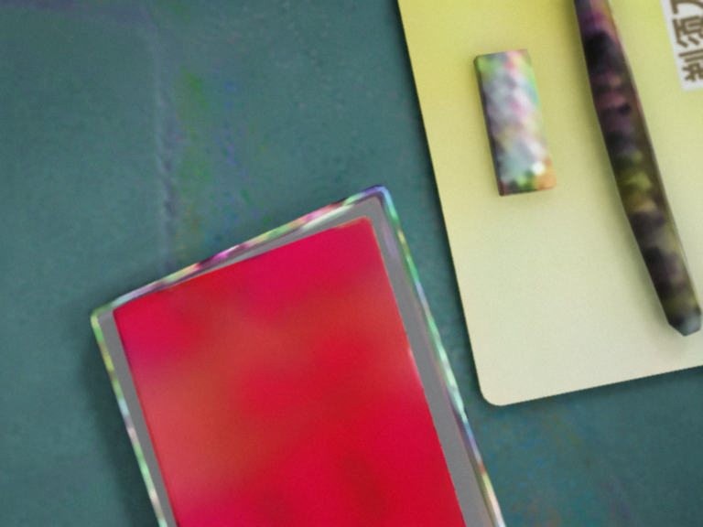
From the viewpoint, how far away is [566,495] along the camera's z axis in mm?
344

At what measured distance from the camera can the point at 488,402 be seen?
34.2 cm

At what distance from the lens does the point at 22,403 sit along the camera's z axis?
12.91 inches

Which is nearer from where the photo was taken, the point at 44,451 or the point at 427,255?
the point at 44,451

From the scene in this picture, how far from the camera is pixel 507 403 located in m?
0.342

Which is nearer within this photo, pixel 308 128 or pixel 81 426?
pixel 81 426

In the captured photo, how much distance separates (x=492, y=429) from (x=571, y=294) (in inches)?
1.68

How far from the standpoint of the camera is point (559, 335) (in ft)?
1.138

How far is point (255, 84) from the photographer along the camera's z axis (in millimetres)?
350

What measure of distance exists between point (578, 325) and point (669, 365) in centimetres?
2.7

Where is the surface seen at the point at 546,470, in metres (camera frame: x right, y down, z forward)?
(0.052, 0.055, 0.344)

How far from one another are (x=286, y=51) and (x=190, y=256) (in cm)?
6.3

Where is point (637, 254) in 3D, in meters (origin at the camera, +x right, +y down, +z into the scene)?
(0.078, -0.002, 0.354)

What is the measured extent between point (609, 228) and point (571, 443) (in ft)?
0.196

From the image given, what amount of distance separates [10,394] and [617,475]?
16.1 centimetres

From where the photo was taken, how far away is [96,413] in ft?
1.083

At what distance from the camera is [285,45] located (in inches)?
13.90

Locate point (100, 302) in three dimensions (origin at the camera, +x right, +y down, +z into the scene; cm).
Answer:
(-6.5, 1.0, 33.5)

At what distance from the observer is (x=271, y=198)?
346 millimetres

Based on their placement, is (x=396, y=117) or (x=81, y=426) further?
(x=396, y=117)

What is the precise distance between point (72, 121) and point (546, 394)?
14.5 cm
